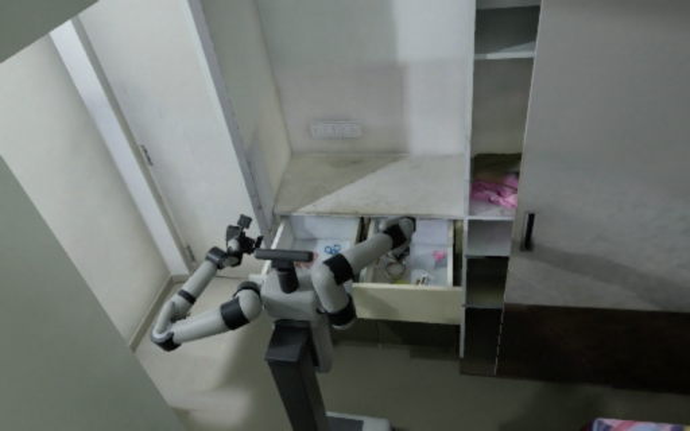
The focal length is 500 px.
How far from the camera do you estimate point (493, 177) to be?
7.290 ft

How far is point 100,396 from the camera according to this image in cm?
114.9

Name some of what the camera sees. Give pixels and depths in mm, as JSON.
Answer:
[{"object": "drawer", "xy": [425, 298], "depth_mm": 1903}, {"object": "pink cloth", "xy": [488, 190], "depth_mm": 2148}]

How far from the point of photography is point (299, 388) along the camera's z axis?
1593mm

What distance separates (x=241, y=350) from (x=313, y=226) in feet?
3.70

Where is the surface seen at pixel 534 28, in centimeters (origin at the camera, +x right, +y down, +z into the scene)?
(67.2, -66.2, 176.8)

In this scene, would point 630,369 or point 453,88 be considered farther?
point 630,369

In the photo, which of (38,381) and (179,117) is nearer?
(38,381)

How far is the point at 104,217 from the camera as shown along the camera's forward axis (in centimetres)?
283.2

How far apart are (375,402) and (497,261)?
100.0 centimetres

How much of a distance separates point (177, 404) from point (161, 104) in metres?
1.66

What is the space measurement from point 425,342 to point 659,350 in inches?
43.96

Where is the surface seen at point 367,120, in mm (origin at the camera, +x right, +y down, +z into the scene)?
(108, -462, 2425)

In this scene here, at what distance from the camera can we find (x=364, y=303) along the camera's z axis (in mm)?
1989

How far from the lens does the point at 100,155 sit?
2792mm

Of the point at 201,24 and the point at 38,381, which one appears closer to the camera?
the point at 38,381

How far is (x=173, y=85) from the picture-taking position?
2.58m

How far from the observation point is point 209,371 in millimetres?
2938
